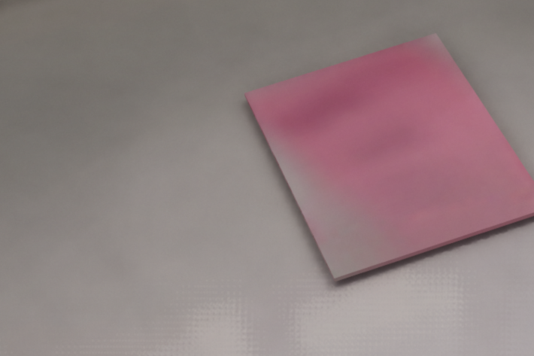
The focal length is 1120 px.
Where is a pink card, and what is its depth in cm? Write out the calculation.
Position in the image: (375, 193)
Edges: (289, 187), (493, 119)
Size in the image = sqrt((493 - 289)**2 + (187 - 119)**2) = 215 px
Physical size ~ 4.3 cm
Depth = focal length * physical size / size in the image = 1120 * 4.3 / 215 = 22.4 cm
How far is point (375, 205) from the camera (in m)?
0.215
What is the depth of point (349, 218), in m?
0.214
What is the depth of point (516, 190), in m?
0.213
